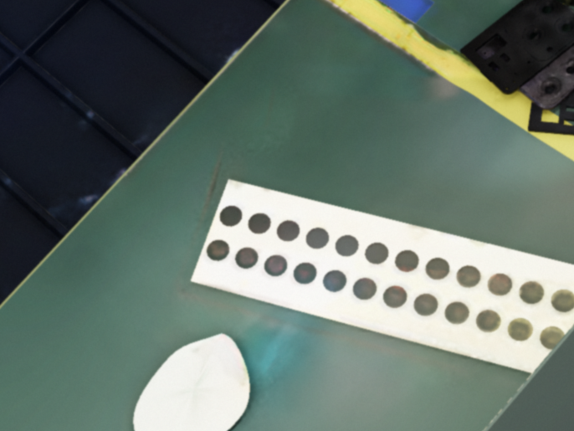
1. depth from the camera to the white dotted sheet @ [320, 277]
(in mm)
1046
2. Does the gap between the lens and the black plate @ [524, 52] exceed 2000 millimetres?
no
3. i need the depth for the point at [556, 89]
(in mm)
1072
